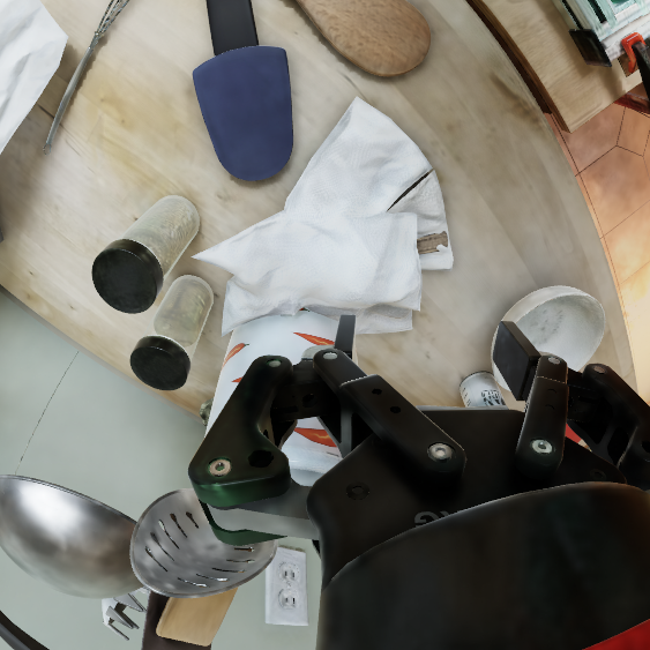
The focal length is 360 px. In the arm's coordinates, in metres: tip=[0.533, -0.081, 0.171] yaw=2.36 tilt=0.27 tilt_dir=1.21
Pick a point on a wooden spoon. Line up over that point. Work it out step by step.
Wooden spoon: at (360, 36)
Spot straight below the gripper: (387, 228)
Error right in the picture ≈ -0.023 m
Error up in the picture ≈ 0.146 m
Picture right, in the arm's axes = (cos(yaw), sin(yaw)) = (cos(2.36), sin(2.36)) = (-0.710, 0.704)
Picture up, in the arm's axes = (-sin(yaw), cos(yaw)) = (-0.704, -0.710)
Move = error right * picture right + error up * picture up = -0.023 * (-0.710, 0.704) + 0.146 * (-0.704, -0.710) = (-0.086, -0.120) m
Target = tip + move = (0.533, -0.081) + (-0.086, -0.120) = (0.447, -0.201) m
Length of the move = sqrt((-0.086)^2 + (-0.120)^2) = 0.148 m
Lined up before the move (within 0.02 m)? 0.148 >= 0.02, so no
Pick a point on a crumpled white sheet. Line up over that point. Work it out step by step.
Crumpled white sheet: at (315, 249)
Spot straight below the gripper: (387, 228)
Error right in the picture ≈ -0.056 m
Error up in the picture ≈ -0.013 m
Picture right, in the arm's axes = (cos(yaw), sin(yaw)) = (cos(2.36), sin(2.36)) = (-0.710, 0.704)
Picture up, in the arm's axes = (-sin(yaw), cos(yaw)) = (-0.704, -0.710)
Move = error right * picture right + error up * picture up = -0.056 * (-0.710, 0.704) + (-0.013) * (-0.704, -0.710) = (0.049, -0.030) m
Target = tip + move = (0.533, -0.081) + (0.049, -0.030) = (0.582, -0.111) m
Length of the move = sqrt(0.049^2 + (-0.030)^2) = 0.057 m
Lined up before the move (within 0.02 m)? 0.057 >= 0.02, so no
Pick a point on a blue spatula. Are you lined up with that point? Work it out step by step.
Blue spatula: at (254, 88)
Spot straight below the gripper: (387, 228)
Error right in the picture ≈ -0.098 m
Error up in the picture ≈ 0.110 m
Picture right, in the arm's axes = (cos(yaw), sin(yaw)) = (cos(2.36), sin(2.36)) = (-0.710, 0.704)
Picture up, in the arm's axes = (-sin(yaw), cos(yaw)) = (-0.704, -0.710)
Move = error right * picture right + error up * picture up = -0.098 * (-0.710, 0.704) + 0.110 * (-0.704, -0.710) = (-0.008, -0.147) m
Target = tip + move = (0.533, -0.081) + (-0.008, -0.147) = (0.525, -0.228) m
Length of the move = sqrt((-0.008)^2 + (-0.147)^2) = 0.147 m
Lined up (within 0.02 m)? 0.147 >= 0.02, so no
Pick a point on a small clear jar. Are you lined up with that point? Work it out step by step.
Small clear jar: at (169, 240)
Spot straight below the gripper: (387, 228)
Error right in the picture ≈ -0.159 m
Error up in the picture ≈ 0.015 m, ignoring height (the point only appears below the landing spot because of the viewpoint)
Picture right, in the arm's axes = (cos(yaw), sin(yaw)) = (cos(2.36), sin(2.36)) = (-0.710, 0.704)
Picture up, in the arm's axes = (-sin(yaw), cos(yaw)) = (-0.704, -0.710)
Move = error right * picture right + error up * picture up = -0.159 * (-0.710, 0.704) + 0.015 * (-0.704, -0.710) = (0.102, -0.123) m
Target = tip + move = (0.533, -0.081) + (0.102, -0.123) = (0.635, -0.204) m
Length of the move = sqrt(0.102^2 + (-0.123)^2) = 0.160 m
Lined up (within 0.02 m)? 0.160 >= 0.02, so no
